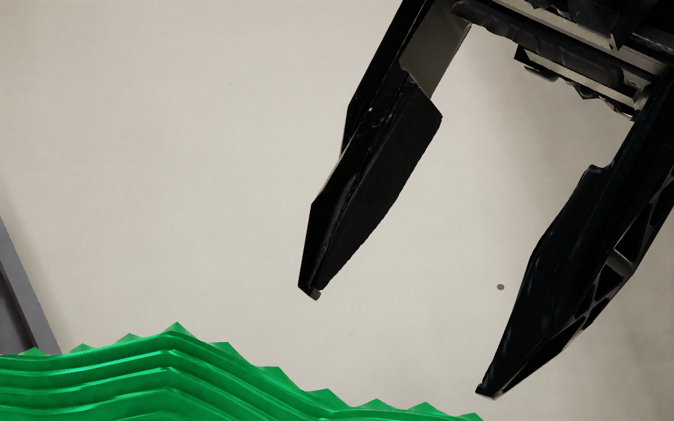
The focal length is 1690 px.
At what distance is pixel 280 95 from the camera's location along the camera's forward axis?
526 millimetres

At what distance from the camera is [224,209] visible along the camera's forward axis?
1.609 feet

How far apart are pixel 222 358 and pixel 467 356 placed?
29.3cm

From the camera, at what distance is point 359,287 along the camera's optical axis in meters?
0.47

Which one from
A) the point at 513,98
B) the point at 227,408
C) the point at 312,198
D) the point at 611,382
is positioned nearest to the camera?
the point at 227,408

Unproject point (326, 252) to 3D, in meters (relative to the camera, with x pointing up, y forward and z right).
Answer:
(-0.009, 0.374, -0.002)

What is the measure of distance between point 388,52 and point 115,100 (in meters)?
0.16

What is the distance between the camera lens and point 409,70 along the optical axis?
380mm

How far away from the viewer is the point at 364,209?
38.0 centimetres

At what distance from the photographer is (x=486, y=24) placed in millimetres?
361

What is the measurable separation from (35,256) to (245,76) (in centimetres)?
9.6

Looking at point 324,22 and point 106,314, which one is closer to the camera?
point 106,314

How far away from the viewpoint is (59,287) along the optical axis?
468 mm

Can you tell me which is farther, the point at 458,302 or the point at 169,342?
the point at 458,302

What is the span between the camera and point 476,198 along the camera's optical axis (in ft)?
1.62

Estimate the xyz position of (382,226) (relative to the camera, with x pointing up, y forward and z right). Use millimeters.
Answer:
(-5, 487, 13)

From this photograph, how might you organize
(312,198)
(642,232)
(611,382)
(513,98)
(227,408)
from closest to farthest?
(227,408)
(642,232)
(611,382)
(312,198)
(513,98)

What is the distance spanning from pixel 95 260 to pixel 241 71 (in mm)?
90

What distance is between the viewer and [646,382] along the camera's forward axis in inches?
17.63

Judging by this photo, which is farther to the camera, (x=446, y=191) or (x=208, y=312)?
(x=446, y=191)

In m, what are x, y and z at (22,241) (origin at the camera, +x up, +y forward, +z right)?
(-0.009, 0.480, -0.089)

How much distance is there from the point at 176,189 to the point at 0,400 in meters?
0.33

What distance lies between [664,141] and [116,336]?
6.74 inches
